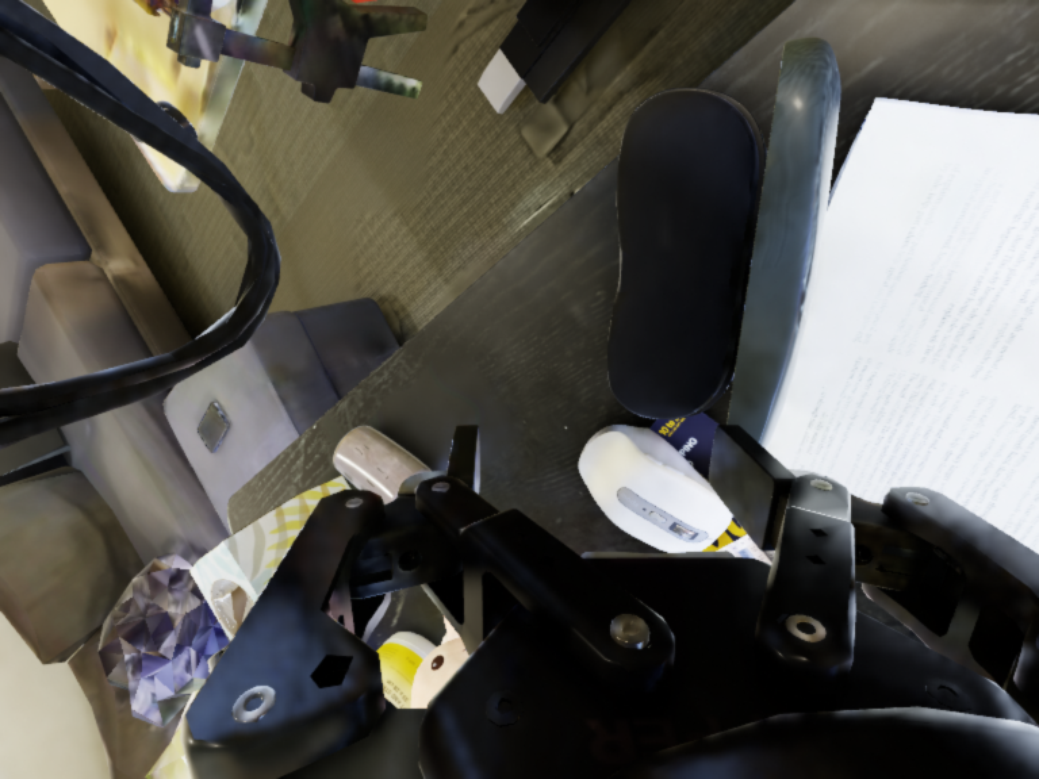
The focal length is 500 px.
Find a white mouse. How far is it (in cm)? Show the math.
Position in the image: (631, 467)
Edge pixels: (594, 435), (706, 547)
Apparent size = √((706 − 594)² + (547 − 435)²) = 158 px
Actual size ≈ 9.7 cm
Depth = focal length × actual size / apparent size = 500 × 9.7 / 158 = 30.7 cm
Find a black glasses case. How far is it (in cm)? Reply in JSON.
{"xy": [694, 277], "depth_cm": 24.2}
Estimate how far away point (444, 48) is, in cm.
110.2
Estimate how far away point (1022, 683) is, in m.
0.08
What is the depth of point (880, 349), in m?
0.25
